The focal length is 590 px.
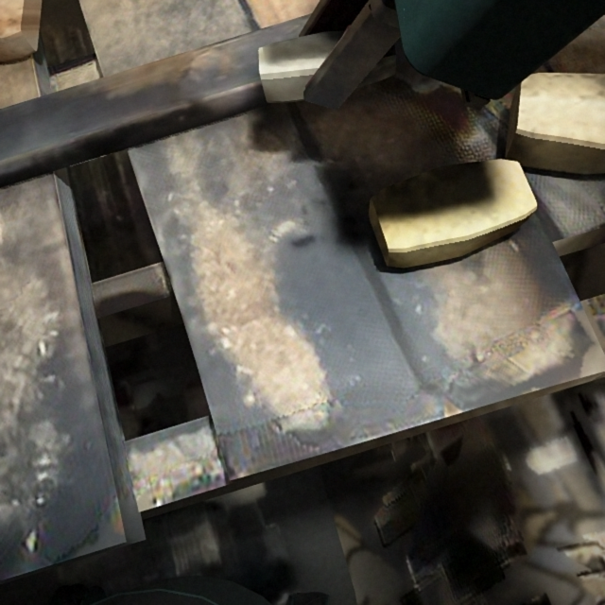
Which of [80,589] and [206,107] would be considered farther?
[80,589]

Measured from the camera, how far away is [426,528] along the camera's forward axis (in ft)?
3.161

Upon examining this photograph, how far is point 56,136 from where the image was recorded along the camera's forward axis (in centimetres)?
31.8

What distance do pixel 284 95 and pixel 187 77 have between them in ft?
0.244

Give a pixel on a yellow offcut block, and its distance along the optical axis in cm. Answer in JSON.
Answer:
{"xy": [467, 203], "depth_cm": 27.5}

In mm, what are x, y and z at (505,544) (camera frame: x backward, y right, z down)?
(-833, 285, 340)

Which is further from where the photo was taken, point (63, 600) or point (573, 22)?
point (63, 600)

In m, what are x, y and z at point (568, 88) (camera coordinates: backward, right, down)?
(-0.288, 0.130, -0.104)

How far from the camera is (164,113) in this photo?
1.045 ft

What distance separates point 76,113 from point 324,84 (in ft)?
0.479

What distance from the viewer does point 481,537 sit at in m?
0.866

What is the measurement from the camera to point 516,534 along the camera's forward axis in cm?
82.2

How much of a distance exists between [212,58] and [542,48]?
0.667 ft

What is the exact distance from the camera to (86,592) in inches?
39.88

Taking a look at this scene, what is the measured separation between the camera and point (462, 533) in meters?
0.896

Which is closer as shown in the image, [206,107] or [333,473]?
[206,107]

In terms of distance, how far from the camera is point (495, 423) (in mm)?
849

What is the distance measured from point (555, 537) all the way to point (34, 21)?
0.815 meters
